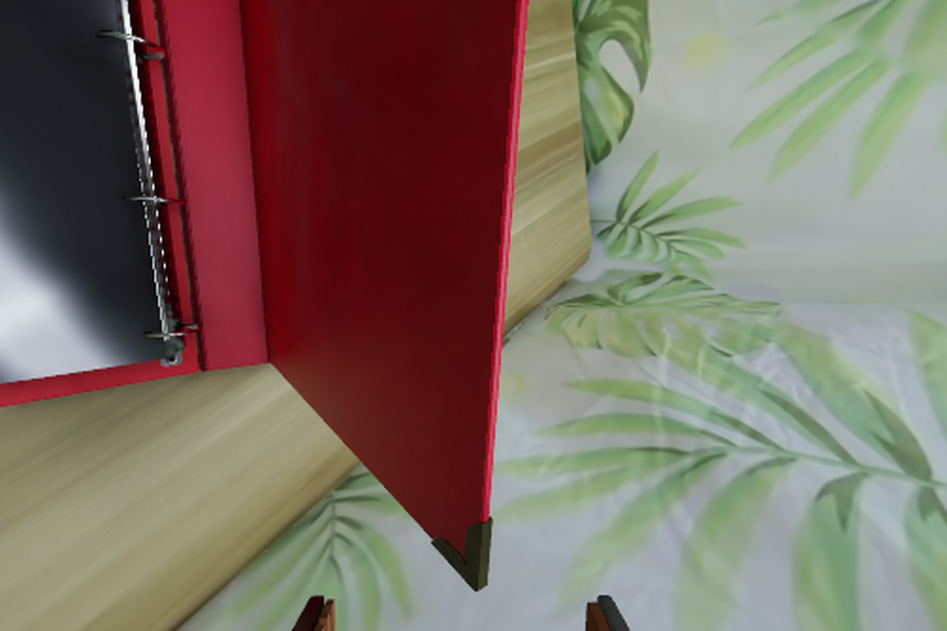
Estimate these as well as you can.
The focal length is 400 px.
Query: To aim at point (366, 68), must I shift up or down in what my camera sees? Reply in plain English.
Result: Up, in its own frame.
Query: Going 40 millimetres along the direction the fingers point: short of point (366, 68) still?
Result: yep
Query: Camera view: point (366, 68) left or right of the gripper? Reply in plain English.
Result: Left, as far as I can tell.
